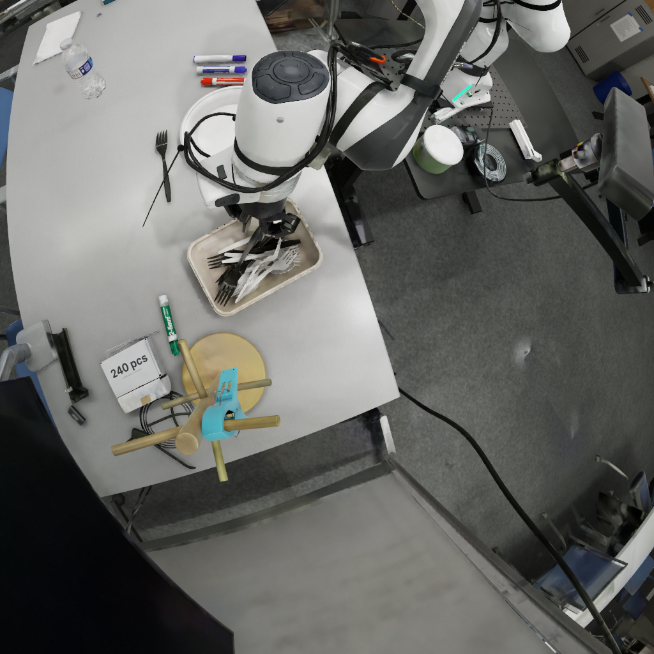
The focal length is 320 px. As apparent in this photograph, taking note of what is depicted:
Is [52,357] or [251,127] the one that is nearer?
[251,127]

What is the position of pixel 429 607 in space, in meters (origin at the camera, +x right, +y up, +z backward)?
(0.261, -0.716, -0.574)

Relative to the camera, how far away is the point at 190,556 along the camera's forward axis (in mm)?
1018

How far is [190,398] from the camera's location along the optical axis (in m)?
0.447

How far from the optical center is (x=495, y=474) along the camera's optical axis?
527 millimetres

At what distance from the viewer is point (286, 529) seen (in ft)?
3.630

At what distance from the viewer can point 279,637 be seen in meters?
0.584

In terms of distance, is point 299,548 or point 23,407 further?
point 299,548

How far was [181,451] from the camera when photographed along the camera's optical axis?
0.258 metres

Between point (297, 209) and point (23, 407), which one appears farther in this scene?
point (297, 209)

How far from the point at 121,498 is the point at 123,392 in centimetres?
110.3

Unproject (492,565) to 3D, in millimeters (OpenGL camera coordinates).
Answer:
(438, -630, -610)

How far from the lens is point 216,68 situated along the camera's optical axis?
549 mm

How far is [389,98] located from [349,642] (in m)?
1.063

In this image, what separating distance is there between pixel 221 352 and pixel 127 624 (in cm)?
50.4

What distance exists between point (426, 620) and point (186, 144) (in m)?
1.061

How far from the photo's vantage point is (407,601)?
61.9 centimetres
